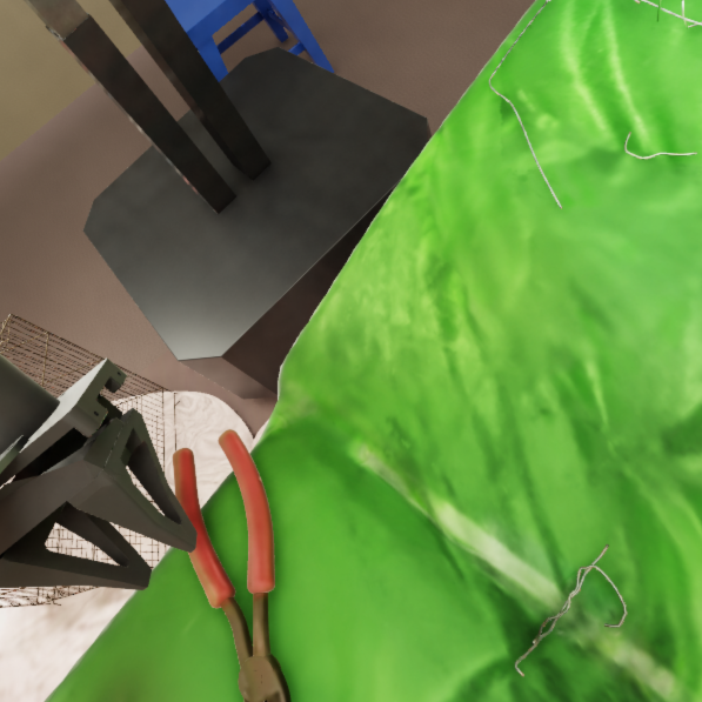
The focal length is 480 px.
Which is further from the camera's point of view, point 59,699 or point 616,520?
point 59,699

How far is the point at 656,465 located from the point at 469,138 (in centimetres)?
26.2

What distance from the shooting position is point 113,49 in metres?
0.669

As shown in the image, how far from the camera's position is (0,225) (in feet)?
5.511

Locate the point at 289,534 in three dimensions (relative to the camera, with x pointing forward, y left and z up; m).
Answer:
(0.288, 0.037, -0.111)

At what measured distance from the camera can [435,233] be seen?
1.149 ft

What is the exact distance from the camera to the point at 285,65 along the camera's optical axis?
1052 mm

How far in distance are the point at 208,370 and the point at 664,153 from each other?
0.726 meters

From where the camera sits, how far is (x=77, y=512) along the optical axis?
10.20 inches

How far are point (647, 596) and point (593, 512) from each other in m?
0.045

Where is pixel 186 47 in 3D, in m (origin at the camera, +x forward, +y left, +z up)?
(0.723, 0.247, 0.455)

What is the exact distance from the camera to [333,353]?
1.186 ft

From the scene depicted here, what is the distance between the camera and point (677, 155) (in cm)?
29.8

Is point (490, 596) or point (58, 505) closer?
point (58, 505)

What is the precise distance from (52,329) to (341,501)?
134.9cm

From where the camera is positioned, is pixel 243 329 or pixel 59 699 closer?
pixel 59 699

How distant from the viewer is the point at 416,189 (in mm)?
369
